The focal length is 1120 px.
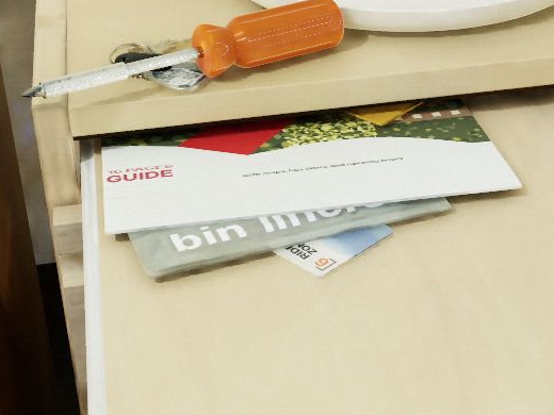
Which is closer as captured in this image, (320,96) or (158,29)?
(320,96)

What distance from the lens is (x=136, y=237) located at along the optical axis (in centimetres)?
55.3

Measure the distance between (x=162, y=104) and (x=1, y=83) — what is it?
0.578m

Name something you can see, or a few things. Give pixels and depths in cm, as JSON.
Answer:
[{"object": "orange screwdriver", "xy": [315, 25], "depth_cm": 63.8}, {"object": "travel card", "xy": [329, 256], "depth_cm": 54.0}]

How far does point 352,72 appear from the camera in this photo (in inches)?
24.91

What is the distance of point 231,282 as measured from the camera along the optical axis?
0.530m

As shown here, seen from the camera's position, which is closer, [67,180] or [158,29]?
[67,180]

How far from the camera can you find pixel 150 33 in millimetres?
687

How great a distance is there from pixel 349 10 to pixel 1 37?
790 mm

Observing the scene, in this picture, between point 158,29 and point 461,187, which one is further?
point 158,29

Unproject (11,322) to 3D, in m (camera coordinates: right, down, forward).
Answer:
(-0.238, 0.103, 1.019)

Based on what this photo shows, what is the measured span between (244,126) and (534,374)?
248 millimetres

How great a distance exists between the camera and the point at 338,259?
1.767 feet

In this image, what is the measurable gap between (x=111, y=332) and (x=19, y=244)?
0.678 metres

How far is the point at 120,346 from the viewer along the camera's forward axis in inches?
19.44

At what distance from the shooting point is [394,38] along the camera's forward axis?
669 mm

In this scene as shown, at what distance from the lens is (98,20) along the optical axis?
0.706 metres

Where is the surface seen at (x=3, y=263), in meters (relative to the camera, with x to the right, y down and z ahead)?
(-0.244, 0.049, 1.011)
